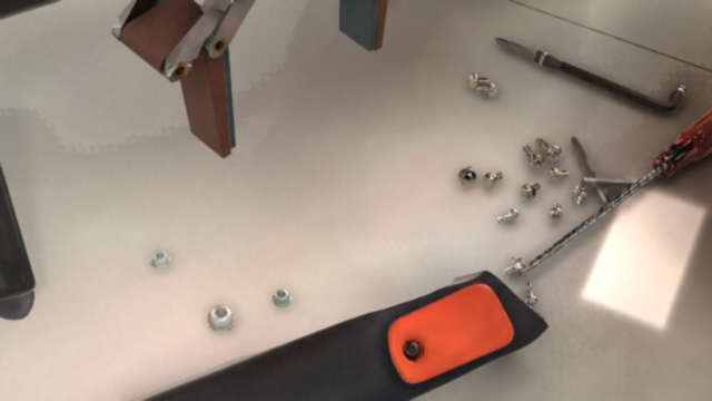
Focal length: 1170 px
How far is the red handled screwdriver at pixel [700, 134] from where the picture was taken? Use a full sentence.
The distance from the camera to the red handled screwdriver at pixel [700, 134] is 90.7 centimeters.
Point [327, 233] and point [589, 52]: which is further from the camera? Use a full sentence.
Of point [327, 233] and point [589, 52], the more remote from the camera is point [589, 52].
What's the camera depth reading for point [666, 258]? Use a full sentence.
From the viewpoint of this photo, point [666, 258] is 85.5 centimeters away.
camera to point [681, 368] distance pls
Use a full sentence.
In camera coordinates, point [681, 368] has a depth of 79.3 centimeters.
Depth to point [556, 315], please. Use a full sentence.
The camera sees point [556, 315] at a depth of 81.4 centimeters.
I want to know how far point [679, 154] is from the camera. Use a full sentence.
From where the picture was taken, point [679, 154] is about 89.6 centimeters away.
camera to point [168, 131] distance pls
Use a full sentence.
Looking through the camera, point [168, 131] is about 90.3 centimeters away.
